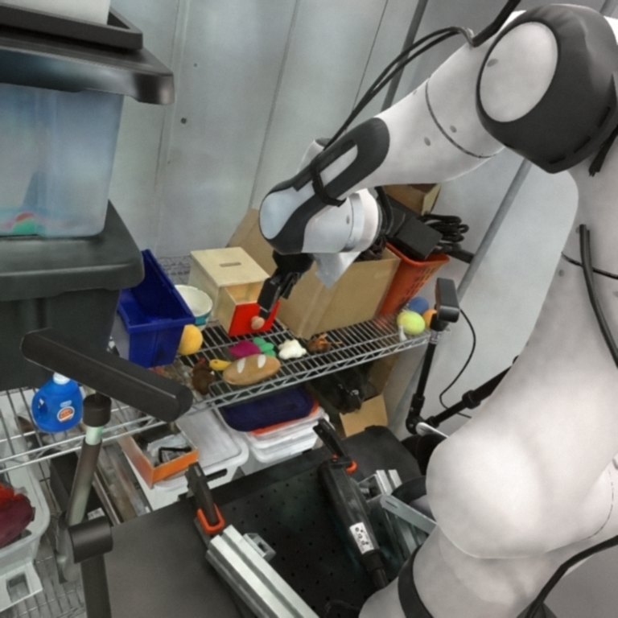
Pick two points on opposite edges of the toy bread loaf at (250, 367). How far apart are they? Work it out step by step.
True span ≈ 5.9 cm
Edge pixels: (247, 356), (256, 382)
Span in pixels = √((256 - 247)² + (382 - 356)²) = 28 px
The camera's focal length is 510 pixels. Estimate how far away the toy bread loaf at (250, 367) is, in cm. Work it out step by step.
Distance from the camera = focal length · true span / span in pixels = 510 · 5.9 / 28 = 107.5 cm
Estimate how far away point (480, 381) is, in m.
1.53
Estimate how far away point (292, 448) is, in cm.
152.1
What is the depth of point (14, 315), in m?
0.80
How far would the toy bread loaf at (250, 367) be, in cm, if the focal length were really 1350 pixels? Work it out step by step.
Distance from the camera = focal length · true span / span in pixels = 1350 · 5.9 / 28 = 284.5 cm
